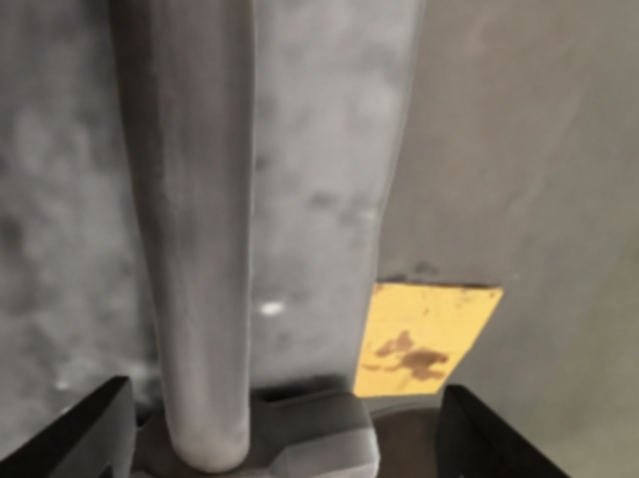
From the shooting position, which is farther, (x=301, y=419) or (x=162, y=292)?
(x=301, y=419)

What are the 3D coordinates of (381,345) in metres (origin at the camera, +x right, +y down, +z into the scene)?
(0.105, 0.186, 1.163)

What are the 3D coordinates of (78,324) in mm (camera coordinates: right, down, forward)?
(-79, 28, 208)

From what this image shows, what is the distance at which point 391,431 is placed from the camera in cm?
131.1

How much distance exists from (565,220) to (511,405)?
1.715ft

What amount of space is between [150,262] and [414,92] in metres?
0.731

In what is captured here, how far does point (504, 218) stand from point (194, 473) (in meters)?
0.931

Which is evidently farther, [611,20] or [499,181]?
[499,181]

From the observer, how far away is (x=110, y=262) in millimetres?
196

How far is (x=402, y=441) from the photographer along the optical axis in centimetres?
129.2

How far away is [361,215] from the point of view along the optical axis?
21.5 cm

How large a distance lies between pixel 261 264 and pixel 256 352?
0.044 metres

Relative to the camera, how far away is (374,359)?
118.3 cm

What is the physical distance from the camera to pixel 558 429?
63.95 inches

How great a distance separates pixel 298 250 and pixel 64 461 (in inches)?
5.53

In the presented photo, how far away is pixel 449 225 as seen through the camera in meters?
1.050

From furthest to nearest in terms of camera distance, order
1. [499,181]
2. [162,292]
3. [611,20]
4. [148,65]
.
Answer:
[499,181], [611,20], [162,292], [148,65]

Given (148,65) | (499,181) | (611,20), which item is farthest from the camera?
(499,181)

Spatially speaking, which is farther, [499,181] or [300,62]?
[499,181]

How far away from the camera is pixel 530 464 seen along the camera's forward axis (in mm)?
83

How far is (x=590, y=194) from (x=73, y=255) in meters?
1.054

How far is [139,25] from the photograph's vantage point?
0.427 feet

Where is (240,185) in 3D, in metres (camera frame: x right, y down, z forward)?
(-0.019, -0.013, 0.159)
